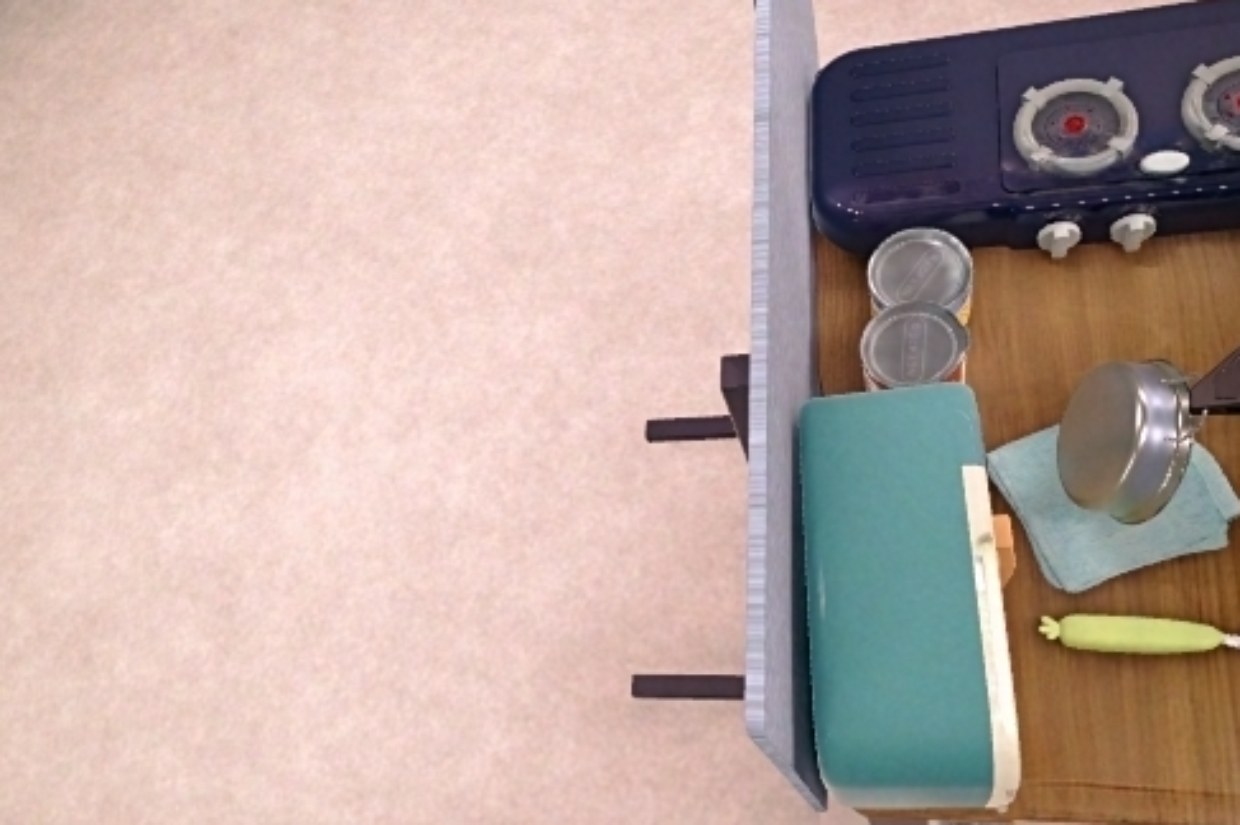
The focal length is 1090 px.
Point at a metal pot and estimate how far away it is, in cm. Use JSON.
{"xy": [1144, 431], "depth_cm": 60.3}
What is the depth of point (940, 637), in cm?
55.2
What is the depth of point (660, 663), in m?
1.453
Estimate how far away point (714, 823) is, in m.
1.358
